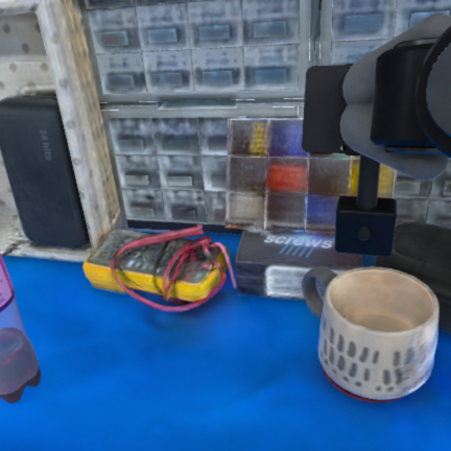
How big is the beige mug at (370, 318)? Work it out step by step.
Physical span ≈ 12.1 cm
Edge pixels: (370, 266), (370, 398)
Span in pixels = 398 − 266 = 132 px
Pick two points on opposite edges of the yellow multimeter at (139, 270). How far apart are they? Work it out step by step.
Physical span ≈ 18.3 cm
Edge pixels: (85, 274), (231, 265)
Span in pixels = √((231 − 85)² + (274 − 265)²) = 146 px
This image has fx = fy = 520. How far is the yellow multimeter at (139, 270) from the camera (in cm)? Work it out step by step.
Depth = focal length × physical span ÷ span in pixels = 520 × 18.3 ÷ 146 = 65.2 cm
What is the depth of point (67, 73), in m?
0.582
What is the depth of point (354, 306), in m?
0.522
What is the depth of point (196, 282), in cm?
58.2
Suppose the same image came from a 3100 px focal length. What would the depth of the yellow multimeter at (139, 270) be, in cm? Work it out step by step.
Depth = focal length × physical span ÷ span in pixels = 3100 × 18.3 ÷ 146 = 388.6 cm
